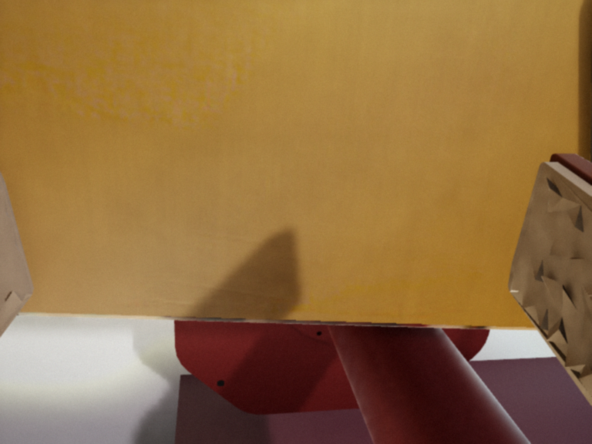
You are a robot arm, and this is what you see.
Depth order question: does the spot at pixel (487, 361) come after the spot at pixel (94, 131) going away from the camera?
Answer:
yes
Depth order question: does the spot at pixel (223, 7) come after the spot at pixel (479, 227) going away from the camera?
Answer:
no
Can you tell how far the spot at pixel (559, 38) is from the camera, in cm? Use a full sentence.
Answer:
The camera sees the spot at pixel (559, 38) at a depth of 11.8 cm.
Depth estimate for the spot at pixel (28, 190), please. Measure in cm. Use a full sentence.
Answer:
The distance from the camera to the spot at pixel (28, 190) is 11.0 cm.
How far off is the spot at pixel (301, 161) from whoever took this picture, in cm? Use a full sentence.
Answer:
The z-distance from the camera to the spot at pixel (301, 161) is 11.8 cm.
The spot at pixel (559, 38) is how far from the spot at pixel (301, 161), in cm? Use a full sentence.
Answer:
The spot at pixel (301, 161) and the spot at pixel (559, 38) sit about 7.0 cm from each other.
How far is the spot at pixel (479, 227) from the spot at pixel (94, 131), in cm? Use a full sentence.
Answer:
The actual distance between the spot at pixel (479, 227) and the spot at pixel (94, 131) is close to 10.2 cm.
